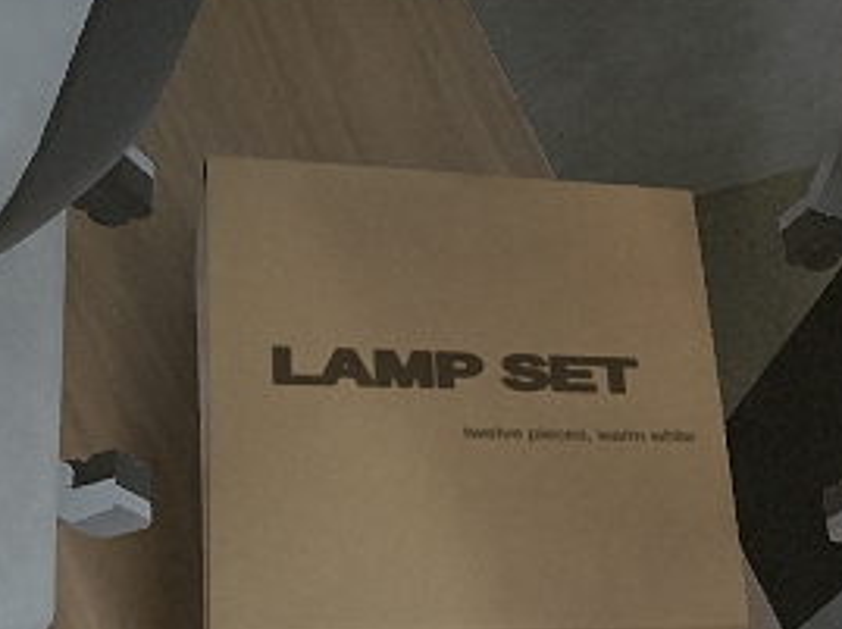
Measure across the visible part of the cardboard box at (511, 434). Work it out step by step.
Real size ≈ 15.2 cm
Edge pixels: (200, 439), (722, 431)
Apparent size = √((722 − 200)² + (439 − 431)²) = 522 px
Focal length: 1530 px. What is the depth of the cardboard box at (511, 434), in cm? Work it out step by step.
Distance = focal length × real size / apparent size = 1530 × 15.2 / 522 = 44.6 cm
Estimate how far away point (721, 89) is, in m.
1.519
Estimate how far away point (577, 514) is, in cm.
44.2
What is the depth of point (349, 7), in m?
0.602
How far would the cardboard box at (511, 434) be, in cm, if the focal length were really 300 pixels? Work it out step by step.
Distance = focal length × real size / apparent size = 300 × 15.2 / 522 = 8.7 cm
